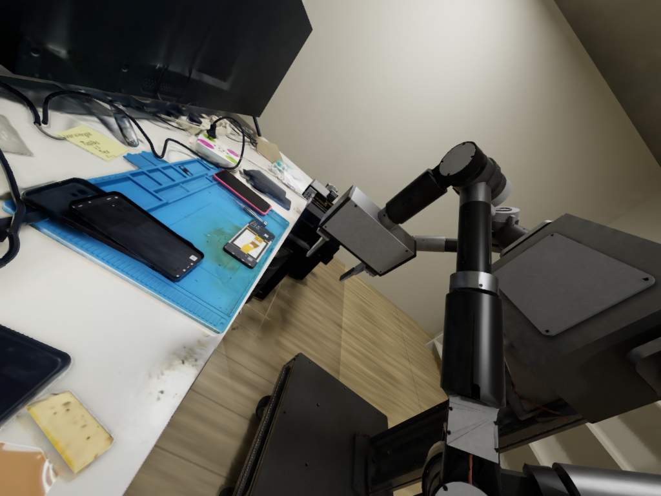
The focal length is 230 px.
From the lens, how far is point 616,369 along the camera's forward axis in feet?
1.27

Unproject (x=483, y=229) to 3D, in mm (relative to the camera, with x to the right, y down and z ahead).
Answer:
(175, -21, 270)

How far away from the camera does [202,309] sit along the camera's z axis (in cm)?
35.2

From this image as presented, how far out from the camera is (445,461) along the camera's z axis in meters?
0.20

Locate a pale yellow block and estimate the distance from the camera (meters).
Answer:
(70, 434), 0.194 meters

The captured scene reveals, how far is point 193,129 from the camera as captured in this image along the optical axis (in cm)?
71.4

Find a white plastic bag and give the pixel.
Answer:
(279,170)

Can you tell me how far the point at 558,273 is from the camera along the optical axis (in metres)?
0.48

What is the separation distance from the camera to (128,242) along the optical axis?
333mm

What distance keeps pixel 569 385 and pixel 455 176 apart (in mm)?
440

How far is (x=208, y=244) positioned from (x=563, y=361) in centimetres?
66.1

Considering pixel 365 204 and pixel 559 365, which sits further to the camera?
pixel 559 365

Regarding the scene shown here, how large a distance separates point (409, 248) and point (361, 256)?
83 mm

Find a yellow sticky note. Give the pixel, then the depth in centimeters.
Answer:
(80, 135), 42.8 centimeters

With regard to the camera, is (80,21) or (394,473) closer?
(80,21)

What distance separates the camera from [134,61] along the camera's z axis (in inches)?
18.63

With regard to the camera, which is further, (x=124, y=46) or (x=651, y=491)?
(x=124, y=46)

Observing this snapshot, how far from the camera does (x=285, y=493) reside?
64.8 centimetres

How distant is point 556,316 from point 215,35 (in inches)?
39.26

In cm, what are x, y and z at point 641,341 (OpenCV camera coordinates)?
(48.0, 14.5, 36.1)

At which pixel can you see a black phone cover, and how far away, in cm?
(175, 260), 36.8 cm
